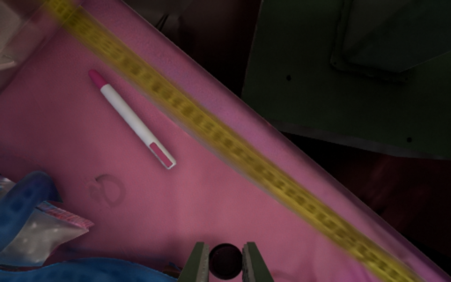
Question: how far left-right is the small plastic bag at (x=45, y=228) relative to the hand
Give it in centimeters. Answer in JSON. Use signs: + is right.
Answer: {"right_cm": -12.1}

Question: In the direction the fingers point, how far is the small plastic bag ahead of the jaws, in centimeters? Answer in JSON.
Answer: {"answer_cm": 2.4}

